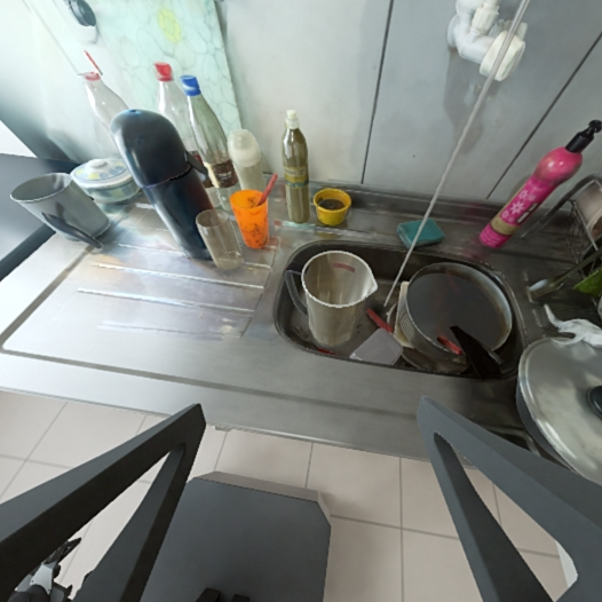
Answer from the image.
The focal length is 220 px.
How far ahead along the tool axis is the spot at 238,363 from the TCP?
[1] 187 mm [2] 289 mm
[2] 289 mm
How far ahead along the tool axis is the spot at 258,294 from the TCP?
[1] 234 mm [2] 415 mm [3] 738 mm
[2] 415 mm
How far ahead along the tool axis is the spot at 563,432 from the TCP?
[1] 228 mm [2] 122 mm [3] 424 mm [4] 789 mm
[2] 122 mm
Lateral offset direction of the spot at 563,432 relative to the TCP: left or right?
[1] right [2] left
[1] right
What direction, left or right, puts the gripper in line with the spot at 258,294?
[1] left [2] right
[1] left
Do I correct left or right to get aligned with the spot at 238,363?
[1] right [2] left
[2] left
